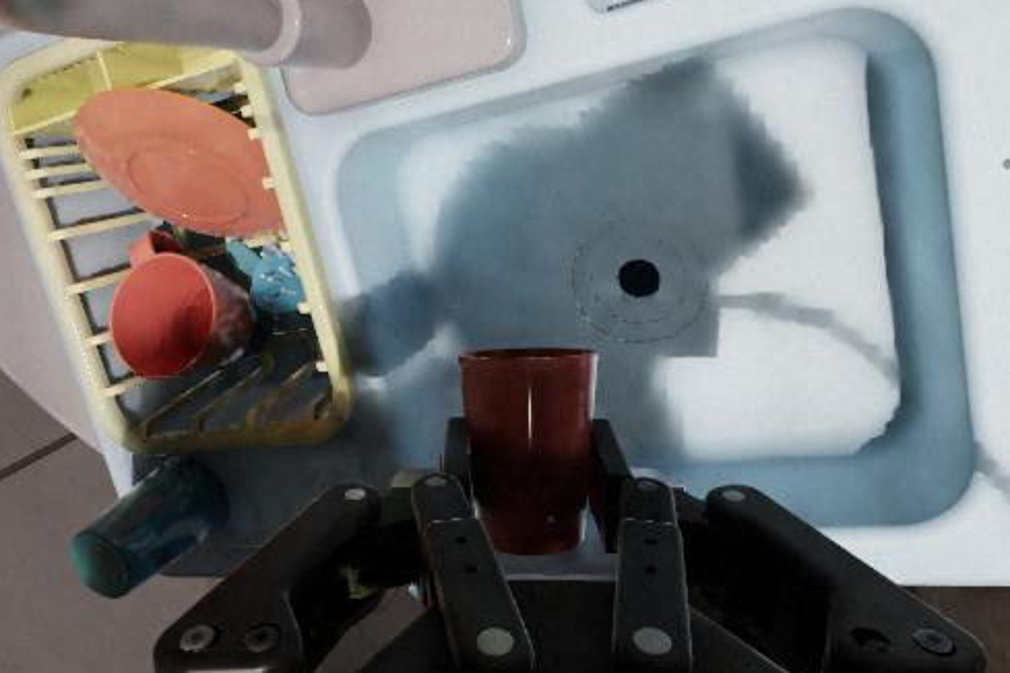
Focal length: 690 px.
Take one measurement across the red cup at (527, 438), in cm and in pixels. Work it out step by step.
Actual size: about 6.3 cm
Opposite edges: (527, 349), (527, 555)
Size in the image = 555 - 349 = 206 px
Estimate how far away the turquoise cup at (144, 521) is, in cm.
29.6
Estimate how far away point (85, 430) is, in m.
0.489
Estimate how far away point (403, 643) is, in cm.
11.6
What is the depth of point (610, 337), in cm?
30.4
